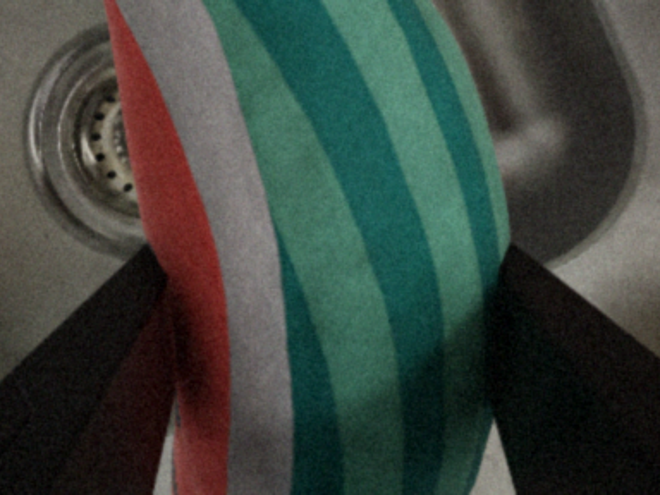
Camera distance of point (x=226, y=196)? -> about 90 mm
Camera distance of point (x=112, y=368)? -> about 84 mm
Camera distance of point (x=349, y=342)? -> about 92 mm
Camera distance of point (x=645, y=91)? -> about 259 mm
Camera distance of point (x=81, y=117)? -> about 427 mm
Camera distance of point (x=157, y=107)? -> about 92 mm
